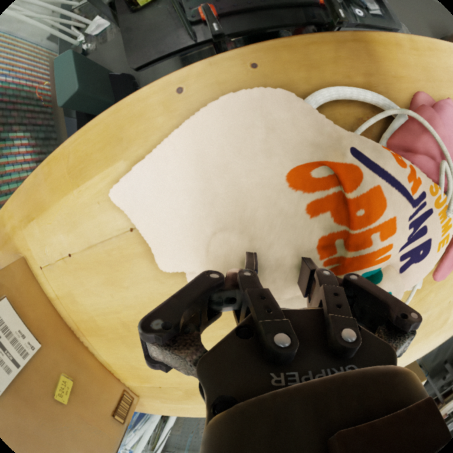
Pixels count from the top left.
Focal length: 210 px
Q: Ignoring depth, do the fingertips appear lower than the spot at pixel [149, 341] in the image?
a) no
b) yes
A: a) no
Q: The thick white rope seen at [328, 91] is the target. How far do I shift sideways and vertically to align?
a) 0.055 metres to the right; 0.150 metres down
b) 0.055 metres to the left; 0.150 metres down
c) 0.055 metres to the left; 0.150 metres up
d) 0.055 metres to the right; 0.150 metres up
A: d) 0.055 metres to the right; 0.150 metres up
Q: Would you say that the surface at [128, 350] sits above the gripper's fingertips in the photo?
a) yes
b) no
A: b) no
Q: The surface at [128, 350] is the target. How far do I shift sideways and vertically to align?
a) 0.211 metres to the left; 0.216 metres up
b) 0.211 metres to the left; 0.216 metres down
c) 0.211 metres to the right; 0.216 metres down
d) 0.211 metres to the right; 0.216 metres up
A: b) 0.211 metres to the left; 0.216 metres down
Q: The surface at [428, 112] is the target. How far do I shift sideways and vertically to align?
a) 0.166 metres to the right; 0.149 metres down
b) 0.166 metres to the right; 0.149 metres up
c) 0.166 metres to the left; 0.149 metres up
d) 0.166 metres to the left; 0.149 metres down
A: b) 0.166 metres to the right; 0.149 metres up
